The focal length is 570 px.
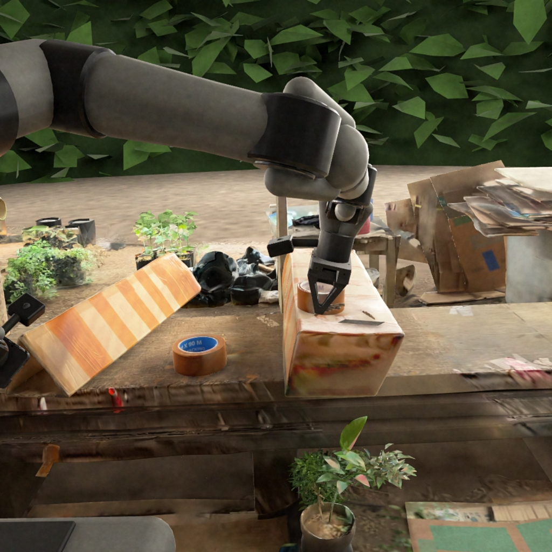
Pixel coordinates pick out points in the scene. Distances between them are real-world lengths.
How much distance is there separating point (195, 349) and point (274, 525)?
1.219 feet

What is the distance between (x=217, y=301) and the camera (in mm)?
2298

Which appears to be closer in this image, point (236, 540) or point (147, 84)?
point (147, 84)

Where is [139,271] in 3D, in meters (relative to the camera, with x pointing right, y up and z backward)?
(-0.328, 0.011, -1.366)

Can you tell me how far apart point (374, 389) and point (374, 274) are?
1.351 metres

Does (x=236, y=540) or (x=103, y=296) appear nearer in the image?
(x=236, y=540)

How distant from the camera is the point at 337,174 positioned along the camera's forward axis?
0.595 metres

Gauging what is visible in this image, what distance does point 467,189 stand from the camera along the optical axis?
2.251 m

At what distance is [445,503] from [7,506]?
0.856 m

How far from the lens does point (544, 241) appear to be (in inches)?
75.82

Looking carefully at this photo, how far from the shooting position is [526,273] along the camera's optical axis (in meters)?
1.986

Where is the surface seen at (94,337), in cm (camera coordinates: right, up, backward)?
(-35.9, -12.2, -112.9)

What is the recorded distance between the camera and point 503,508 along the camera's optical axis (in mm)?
1092

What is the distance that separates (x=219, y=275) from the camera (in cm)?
237.6

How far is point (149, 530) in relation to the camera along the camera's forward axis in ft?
2.632

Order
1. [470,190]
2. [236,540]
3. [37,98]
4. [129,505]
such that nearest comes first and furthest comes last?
1. [37,98]
2. [236,540]
3. [129,505]
4. [470,190]

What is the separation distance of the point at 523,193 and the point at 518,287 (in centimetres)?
33.2
